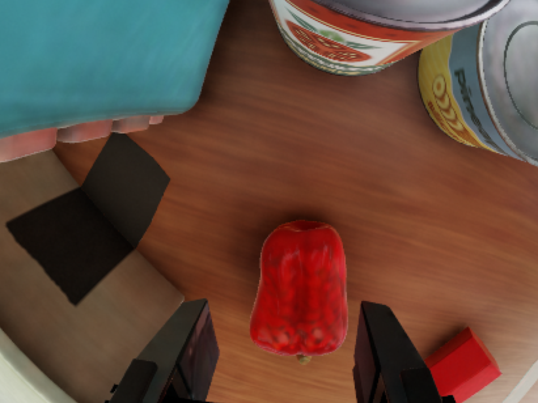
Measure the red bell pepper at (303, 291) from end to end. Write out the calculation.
Actual size ~ 6.3 cm
Opposite edges: (293, 355), (315, 221)
Size in pixels = sqrt((315 - 293)**2 + (355 - 221)**2) = 136 px
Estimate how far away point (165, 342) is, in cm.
7.8
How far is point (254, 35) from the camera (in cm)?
11.7
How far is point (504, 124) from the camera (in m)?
0.081
